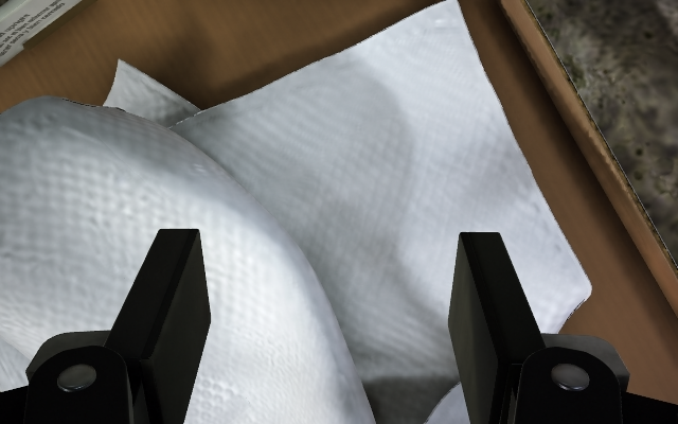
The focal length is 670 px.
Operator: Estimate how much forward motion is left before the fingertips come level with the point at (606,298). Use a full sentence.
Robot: In the pointing direction, the distance still to close between the jaws and the point at (606,298) is 17.1 centimetres.
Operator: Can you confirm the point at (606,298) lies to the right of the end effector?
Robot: yes
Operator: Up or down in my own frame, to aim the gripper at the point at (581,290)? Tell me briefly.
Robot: Move the gripper down.
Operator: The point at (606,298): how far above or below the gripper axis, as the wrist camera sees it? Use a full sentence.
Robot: The up/down move of the end effector in its own frame that lines it up with the point at (606,298) is 12.7 centimetres down.
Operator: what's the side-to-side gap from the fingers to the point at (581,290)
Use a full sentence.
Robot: Taken left-right from the claw, the point at (581,290) is located 10.4 centimetres to the right.
